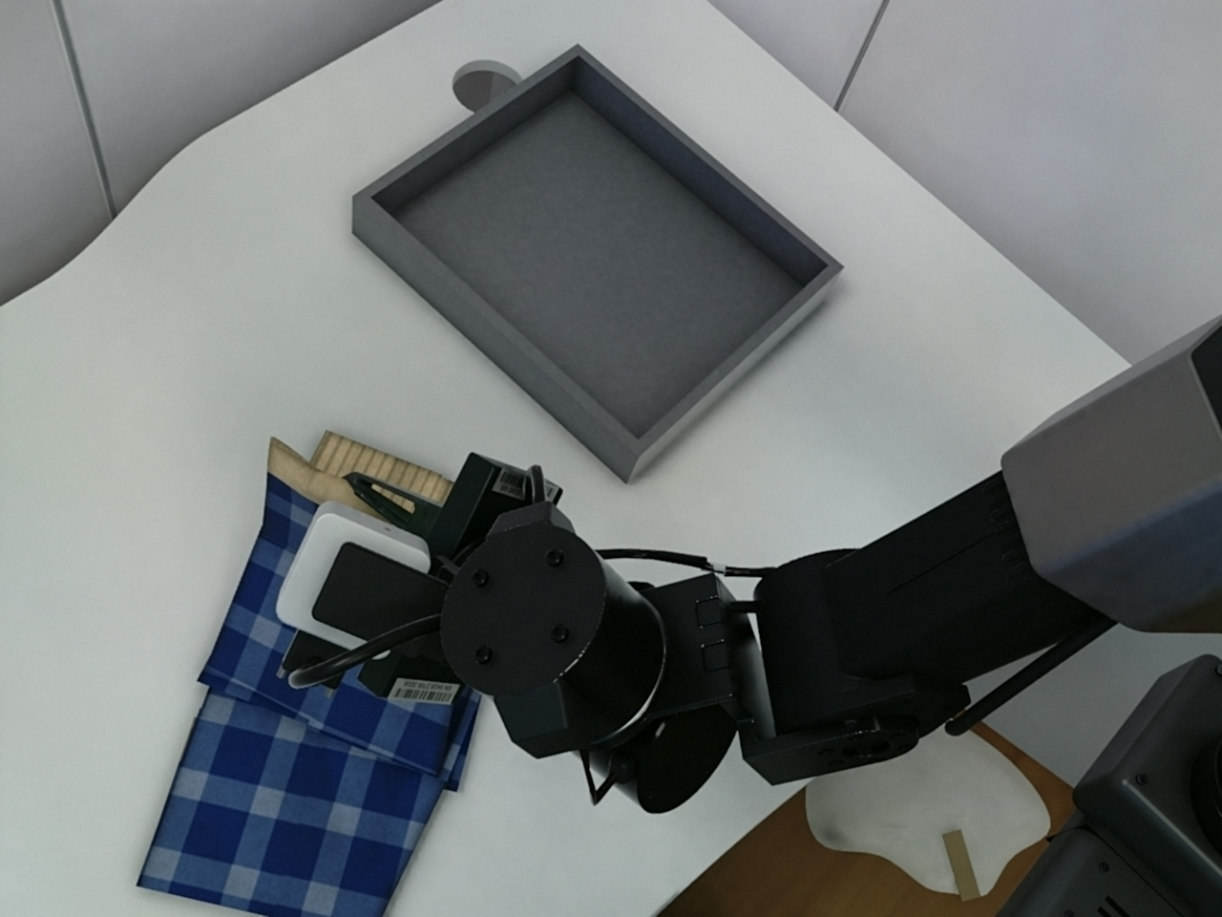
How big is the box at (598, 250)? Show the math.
Actual span ≈ 25.2 cm
Endpoints: (459, 123), (738, 379)
Span in pixels = √((738 − 459)² + (379 − 123)²) = 379 px
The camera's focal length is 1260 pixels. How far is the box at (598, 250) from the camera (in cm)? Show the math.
Depth = focal length × actual span / span in pixels = 1260 × 25.2 / 379 = 83.8 cm
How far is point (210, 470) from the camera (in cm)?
73.1
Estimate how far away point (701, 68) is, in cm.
94.7
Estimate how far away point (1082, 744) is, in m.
1.412
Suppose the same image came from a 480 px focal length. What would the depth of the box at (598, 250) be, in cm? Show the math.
Depth = focal length × actual span / span in pixels = 480 × 25.2 / 379 = 31.9 cm
